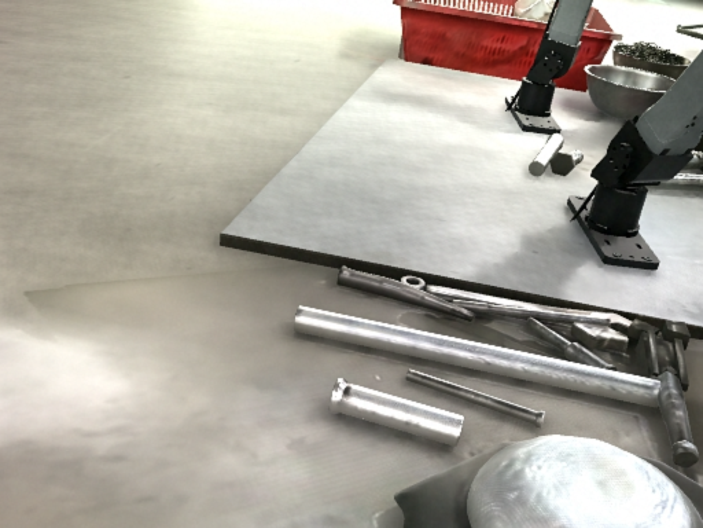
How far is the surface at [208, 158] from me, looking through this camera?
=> It's 1.198 metres away.
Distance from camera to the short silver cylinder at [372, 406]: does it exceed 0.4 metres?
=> yep
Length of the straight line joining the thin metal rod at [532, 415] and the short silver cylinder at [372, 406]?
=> 0.144 metres
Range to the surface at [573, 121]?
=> 1.591 metres or so.
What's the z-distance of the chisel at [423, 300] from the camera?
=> Looks like 0.878 metres.
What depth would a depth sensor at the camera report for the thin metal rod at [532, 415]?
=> I'd estimate 0.716 metres.
